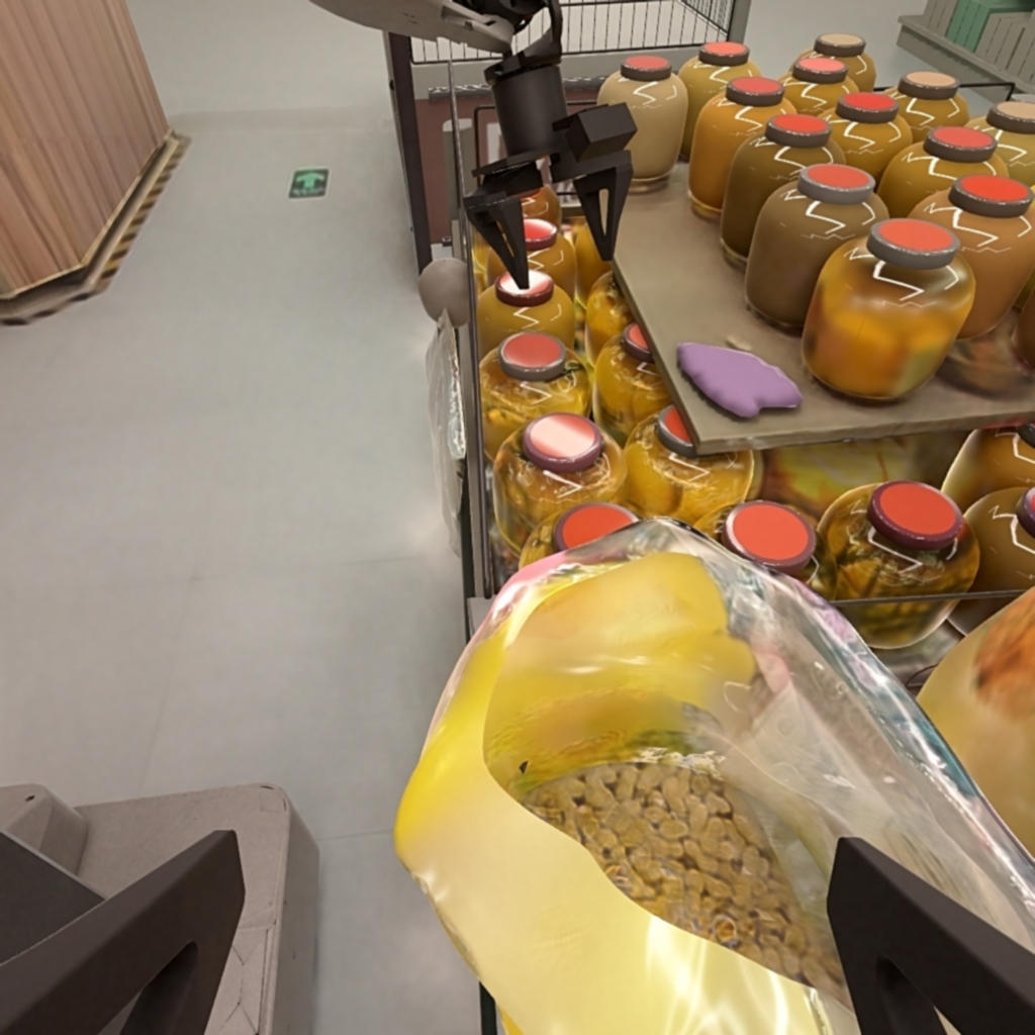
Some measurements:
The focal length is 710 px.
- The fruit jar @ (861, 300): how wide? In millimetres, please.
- 125 mm
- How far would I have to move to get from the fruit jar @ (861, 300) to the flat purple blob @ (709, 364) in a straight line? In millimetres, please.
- 137 mm
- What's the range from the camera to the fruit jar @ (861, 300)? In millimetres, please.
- 593 mm
